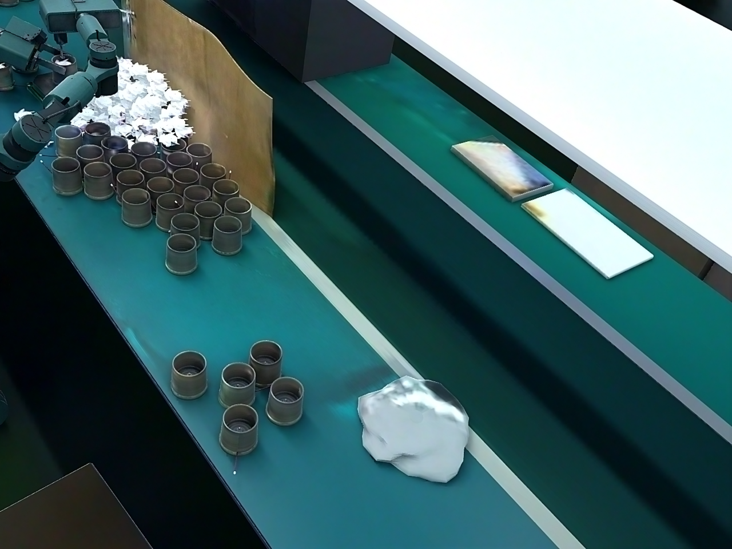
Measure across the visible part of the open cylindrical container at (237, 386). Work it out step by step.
Real size ≈ 8.5 cm
Edge pixels: (220, 404), (254, 370)
Size in the image = √((254 − 220)² + (404 − 370)²) = 48 px
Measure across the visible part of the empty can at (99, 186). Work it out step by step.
Real size ≈ 8.6 cm
Edge pixels: (99, 161), (99, 201)
Size in the image = 201 − 161 = 40 px
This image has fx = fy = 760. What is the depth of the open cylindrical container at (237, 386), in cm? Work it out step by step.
Depth = focal length × real size / size in the image = 760 × 8.5 / 48 = 134.6 cm
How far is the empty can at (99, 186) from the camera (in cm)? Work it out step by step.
Depth = focal length × real size / size in the image = 760 × 8.6 / 40 = 163.4 cm
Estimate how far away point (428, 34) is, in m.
1.051
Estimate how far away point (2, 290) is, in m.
2.400
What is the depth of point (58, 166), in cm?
165.0
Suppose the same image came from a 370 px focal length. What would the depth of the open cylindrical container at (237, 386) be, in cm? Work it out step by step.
Depth = focal length × real size / size in the image = 370 × 8.5 / 48 = 65.5 cm
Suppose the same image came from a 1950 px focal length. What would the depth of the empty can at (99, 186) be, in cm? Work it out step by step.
Depth = focal length × real size / size in the image = 1950 × 8.6 / 40 = 419.2 cm
